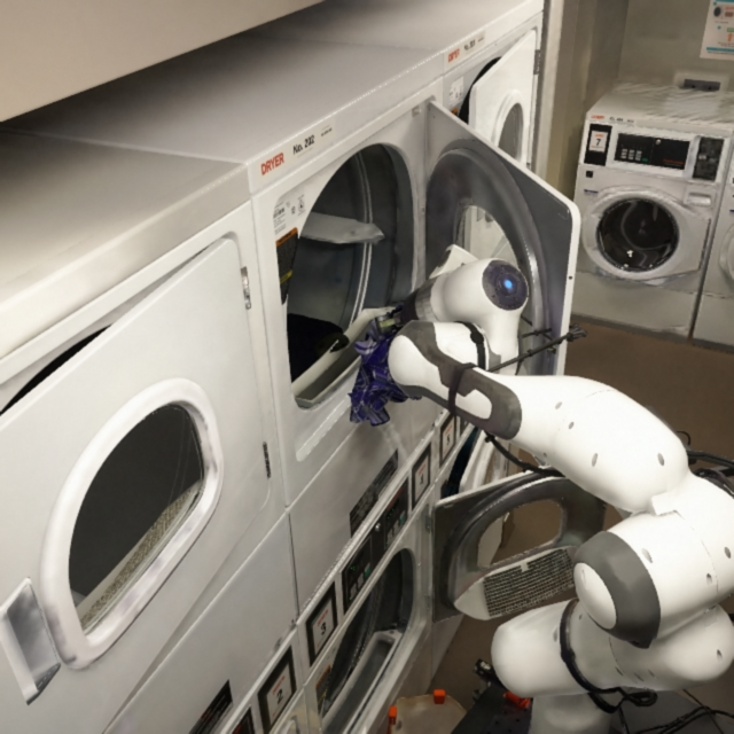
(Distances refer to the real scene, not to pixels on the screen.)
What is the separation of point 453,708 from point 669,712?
2.939ft

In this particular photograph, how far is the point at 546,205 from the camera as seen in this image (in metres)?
1.221

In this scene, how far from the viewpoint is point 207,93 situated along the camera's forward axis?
55.28 inches

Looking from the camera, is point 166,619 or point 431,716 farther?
point 431,716

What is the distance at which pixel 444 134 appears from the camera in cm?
156.4

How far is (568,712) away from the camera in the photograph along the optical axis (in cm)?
115.1

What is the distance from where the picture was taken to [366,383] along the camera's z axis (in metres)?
1.461

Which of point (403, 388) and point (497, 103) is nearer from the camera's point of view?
point (403, 388)

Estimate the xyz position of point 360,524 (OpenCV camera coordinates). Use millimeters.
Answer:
(-13, 333, 1777)

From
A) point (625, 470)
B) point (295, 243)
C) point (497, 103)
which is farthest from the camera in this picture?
point (497, 103)

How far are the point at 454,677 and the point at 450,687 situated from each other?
43mm

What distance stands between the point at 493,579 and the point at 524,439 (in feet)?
5.148

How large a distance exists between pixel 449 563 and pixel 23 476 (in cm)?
164.1

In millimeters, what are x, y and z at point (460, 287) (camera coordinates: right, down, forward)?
(123, -105, 1109)

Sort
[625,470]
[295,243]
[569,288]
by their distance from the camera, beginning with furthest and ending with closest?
[295,243] → [569,288] → [625,470]

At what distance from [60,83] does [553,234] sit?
0.706 meters

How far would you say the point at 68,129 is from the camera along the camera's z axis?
49.64 inches

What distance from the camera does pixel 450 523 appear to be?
2.240 meters

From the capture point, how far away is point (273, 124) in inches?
49.01

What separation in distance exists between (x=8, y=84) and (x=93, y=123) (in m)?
0.565

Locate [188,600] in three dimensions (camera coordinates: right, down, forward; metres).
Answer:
(-0.246, 0.322, 1.161)

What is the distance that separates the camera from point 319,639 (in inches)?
67.45
